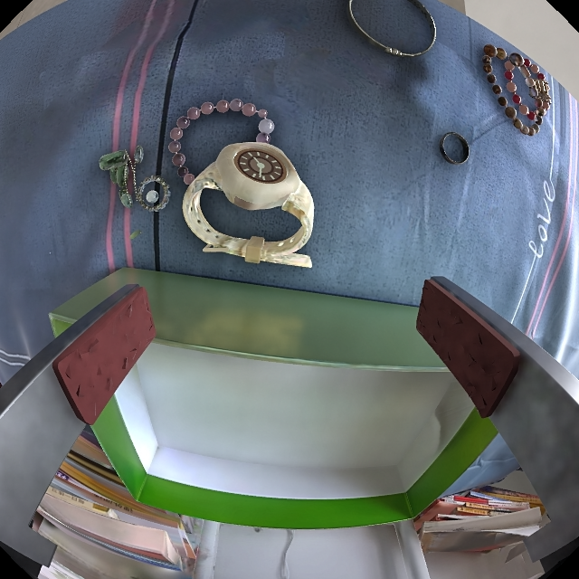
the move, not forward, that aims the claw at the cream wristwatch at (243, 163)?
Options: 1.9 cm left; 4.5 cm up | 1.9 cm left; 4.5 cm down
1.9 cm left; 4.5 cm up
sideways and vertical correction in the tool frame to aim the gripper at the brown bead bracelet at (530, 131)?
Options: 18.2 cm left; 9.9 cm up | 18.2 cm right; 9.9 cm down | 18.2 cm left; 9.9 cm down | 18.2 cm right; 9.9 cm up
18.2 cm right; 9.9 cm up
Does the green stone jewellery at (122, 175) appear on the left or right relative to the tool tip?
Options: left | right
left
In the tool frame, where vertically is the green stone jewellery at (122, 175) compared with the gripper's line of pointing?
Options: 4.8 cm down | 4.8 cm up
4.8 cm up
